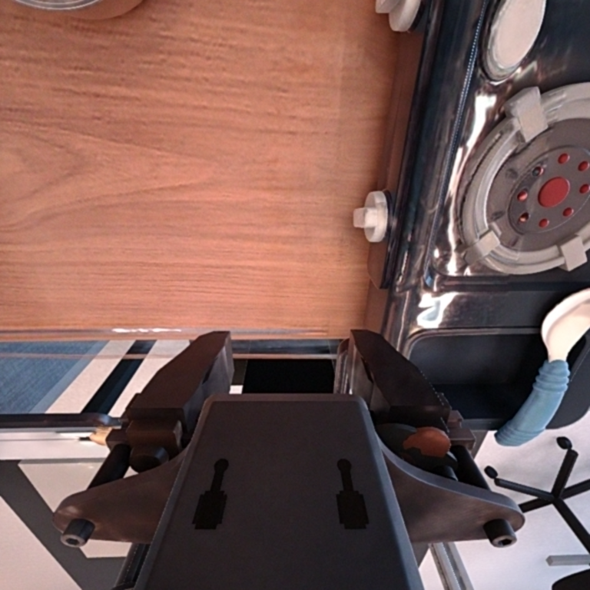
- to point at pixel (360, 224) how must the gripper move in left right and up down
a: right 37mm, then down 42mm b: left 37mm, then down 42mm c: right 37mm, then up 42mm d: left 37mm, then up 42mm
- c
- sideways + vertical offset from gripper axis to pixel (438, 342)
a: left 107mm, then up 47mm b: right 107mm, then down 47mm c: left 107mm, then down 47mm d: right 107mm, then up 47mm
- b
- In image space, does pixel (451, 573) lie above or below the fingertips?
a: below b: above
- a
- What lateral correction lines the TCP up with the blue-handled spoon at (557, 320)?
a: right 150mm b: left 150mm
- a
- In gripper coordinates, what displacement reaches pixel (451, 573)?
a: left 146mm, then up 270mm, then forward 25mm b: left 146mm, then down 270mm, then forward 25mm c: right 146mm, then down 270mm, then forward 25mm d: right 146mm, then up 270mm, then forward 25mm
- c
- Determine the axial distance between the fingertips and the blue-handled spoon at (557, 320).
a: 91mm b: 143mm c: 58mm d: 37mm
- d
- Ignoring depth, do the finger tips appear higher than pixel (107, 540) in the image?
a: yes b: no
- a
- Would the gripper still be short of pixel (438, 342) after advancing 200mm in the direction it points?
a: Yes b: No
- b
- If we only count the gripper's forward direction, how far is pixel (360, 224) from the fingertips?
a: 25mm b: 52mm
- b
